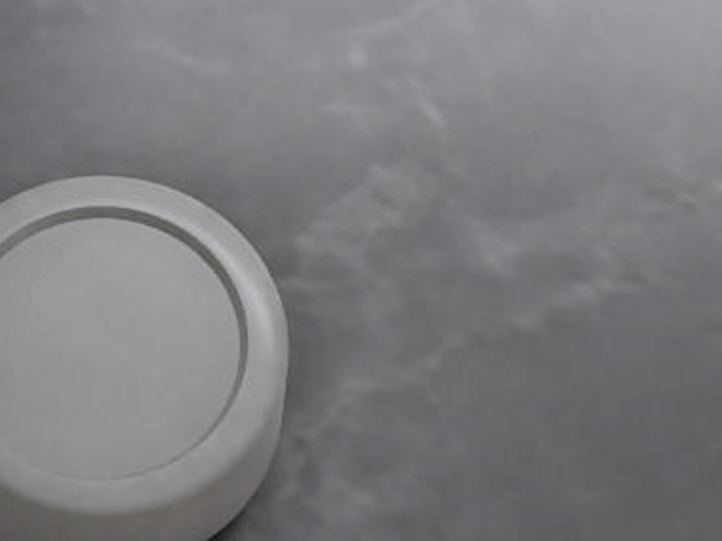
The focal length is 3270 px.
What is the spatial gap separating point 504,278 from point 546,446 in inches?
0.95

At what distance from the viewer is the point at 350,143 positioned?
0.438 meters

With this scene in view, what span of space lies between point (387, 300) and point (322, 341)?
11mm

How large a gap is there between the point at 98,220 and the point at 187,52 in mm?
43

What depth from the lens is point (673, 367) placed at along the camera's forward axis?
16.88 inches

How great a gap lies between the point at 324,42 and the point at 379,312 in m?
0.040

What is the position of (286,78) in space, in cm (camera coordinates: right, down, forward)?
(-1.0, -2.6, 44.1)

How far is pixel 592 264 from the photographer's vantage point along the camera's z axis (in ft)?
1.423

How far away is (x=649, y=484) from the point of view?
42.2cm

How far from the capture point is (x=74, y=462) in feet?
1.296

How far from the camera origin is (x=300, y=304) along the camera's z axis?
42.9cm

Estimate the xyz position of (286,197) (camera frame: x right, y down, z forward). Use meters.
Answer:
(-0.010, -0.010, 0.435)

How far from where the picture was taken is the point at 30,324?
0.401 meters

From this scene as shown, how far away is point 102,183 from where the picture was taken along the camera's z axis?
40.8 centimetres

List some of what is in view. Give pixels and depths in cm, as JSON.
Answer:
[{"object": "white cylinder", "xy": [131, 387], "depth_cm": 39.9}]
